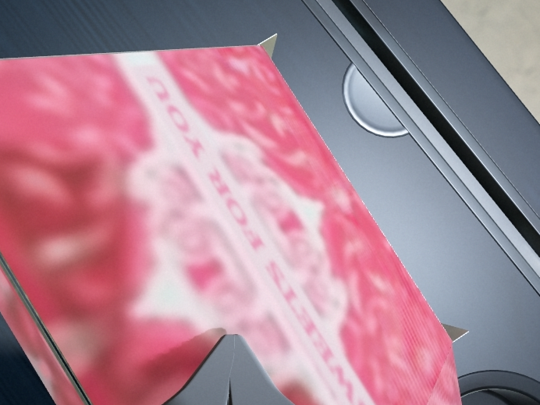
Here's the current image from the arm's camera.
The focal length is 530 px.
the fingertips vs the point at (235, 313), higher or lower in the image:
lower
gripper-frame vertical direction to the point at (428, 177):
down
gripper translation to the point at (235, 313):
right: 0.0 cm, then up: 0.0 cm, then forward: 1.7 cm
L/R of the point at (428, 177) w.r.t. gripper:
right
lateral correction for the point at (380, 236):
right
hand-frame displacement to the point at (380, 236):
right: 5.6 cm, then down: 1.4 cm, then forward: 9.3 cm
